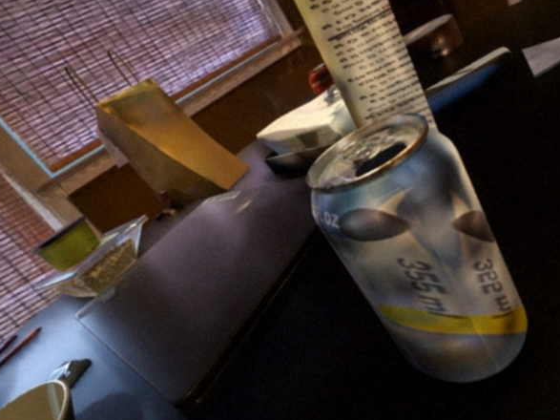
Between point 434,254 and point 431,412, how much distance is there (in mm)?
90

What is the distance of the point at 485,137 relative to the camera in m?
0.317

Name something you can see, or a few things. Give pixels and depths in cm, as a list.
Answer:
- soda can (407, 203): 11.1 cm
- black laptop (221, 300): 30.8 cm
- brown paper bag (130, 119): 64.9 cm

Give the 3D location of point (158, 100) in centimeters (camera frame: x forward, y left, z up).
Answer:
(68.4, 24.4, 22.4)

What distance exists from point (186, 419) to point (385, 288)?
0.198 meters

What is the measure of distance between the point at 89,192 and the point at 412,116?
4.702ft

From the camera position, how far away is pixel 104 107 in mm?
628

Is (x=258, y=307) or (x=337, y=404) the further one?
(x=258, y=307)

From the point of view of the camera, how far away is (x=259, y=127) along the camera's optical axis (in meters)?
1.771

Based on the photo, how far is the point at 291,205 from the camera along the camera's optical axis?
0.394 metres

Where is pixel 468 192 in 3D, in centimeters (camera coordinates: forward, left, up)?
(12.2, -7.2, 0.7)

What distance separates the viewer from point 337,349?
0.221 m

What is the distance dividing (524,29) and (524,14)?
10.4 cm

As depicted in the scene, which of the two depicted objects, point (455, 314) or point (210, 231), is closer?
point (455, 314)

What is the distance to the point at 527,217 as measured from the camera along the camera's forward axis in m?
0.212

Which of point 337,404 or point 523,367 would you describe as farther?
point 337,404

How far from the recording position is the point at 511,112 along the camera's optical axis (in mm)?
326

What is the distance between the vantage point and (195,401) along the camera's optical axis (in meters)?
0.238
